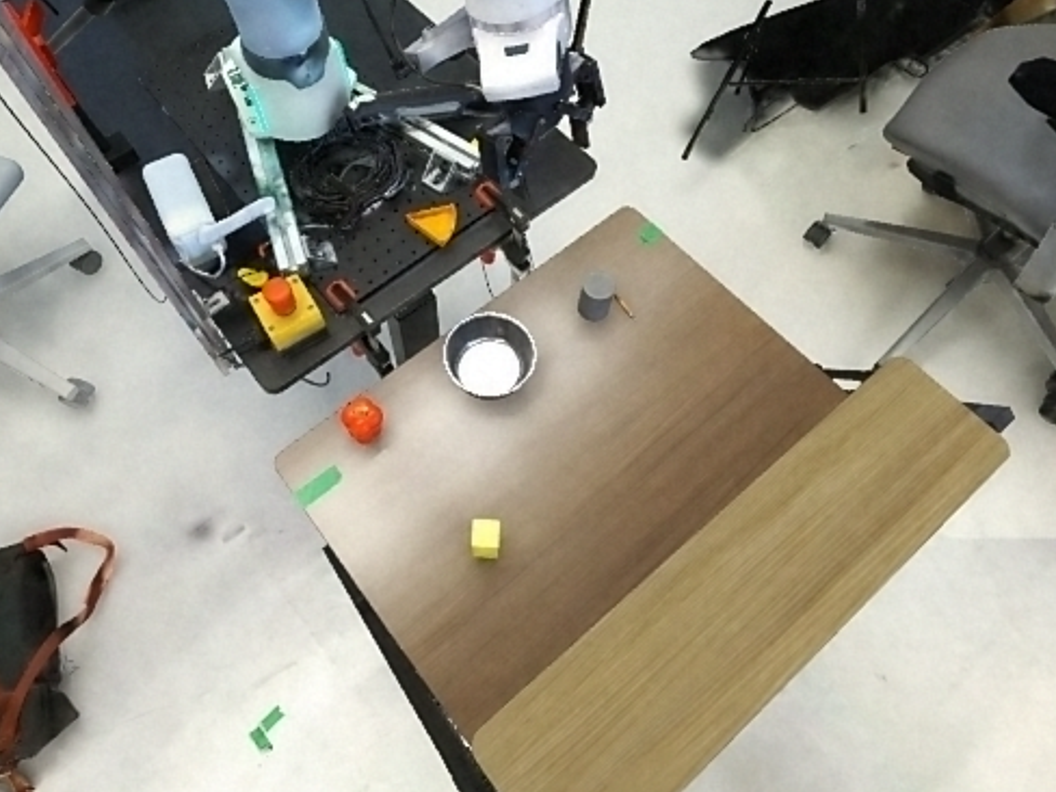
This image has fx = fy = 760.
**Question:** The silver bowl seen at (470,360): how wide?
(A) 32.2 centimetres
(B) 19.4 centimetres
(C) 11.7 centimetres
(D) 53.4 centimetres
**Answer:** C

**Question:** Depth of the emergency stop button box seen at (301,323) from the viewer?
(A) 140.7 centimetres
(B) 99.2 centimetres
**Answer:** B

